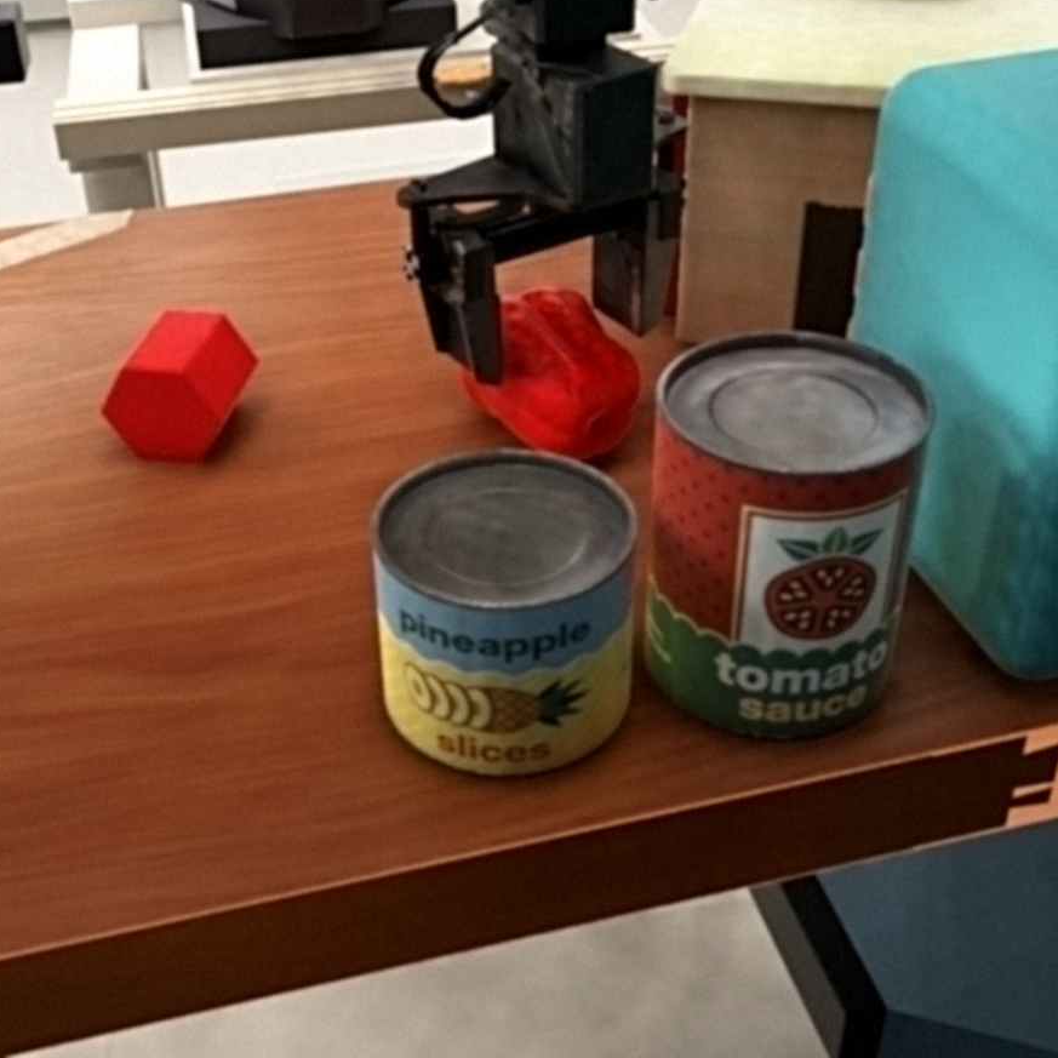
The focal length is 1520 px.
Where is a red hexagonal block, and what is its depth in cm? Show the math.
Location: (150, 412)
Endpoints: (135, 456), (222, 312)
Size in pixels = √((222 - 135)² + (456 - 312)²) = 168 px
Actual size ≈ 5.7 cm
Distance = focal length · actual size / size in pixels = 1520 · 5.7 / 168 = 51.6 cm
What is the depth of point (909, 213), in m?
0.393
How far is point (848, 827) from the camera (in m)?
0.411
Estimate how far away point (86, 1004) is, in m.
0.378
